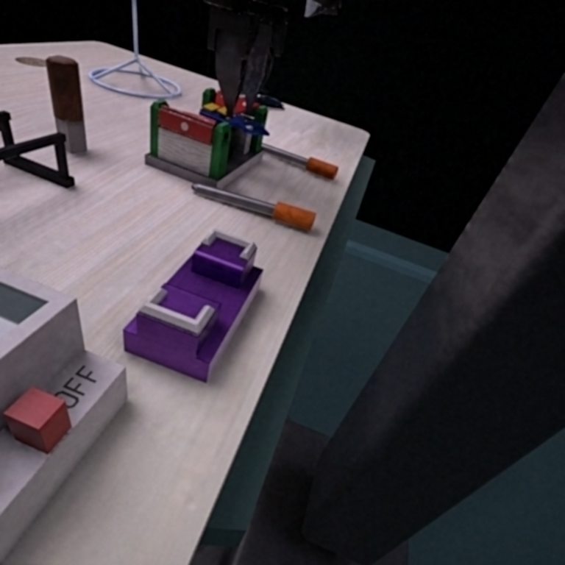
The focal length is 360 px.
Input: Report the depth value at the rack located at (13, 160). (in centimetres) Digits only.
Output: 31.1
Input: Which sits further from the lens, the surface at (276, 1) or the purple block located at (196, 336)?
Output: surface at (276, 1)
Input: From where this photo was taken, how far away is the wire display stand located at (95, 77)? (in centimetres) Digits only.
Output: 54.0
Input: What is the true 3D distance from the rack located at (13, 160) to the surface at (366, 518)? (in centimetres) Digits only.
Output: 49.0
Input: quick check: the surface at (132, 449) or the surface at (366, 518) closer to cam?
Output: surface at (132, 449)
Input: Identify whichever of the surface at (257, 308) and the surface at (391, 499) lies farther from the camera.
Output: surface at (391, 499)
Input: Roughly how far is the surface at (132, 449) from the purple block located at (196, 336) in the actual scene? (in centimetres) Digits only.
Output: 5.7
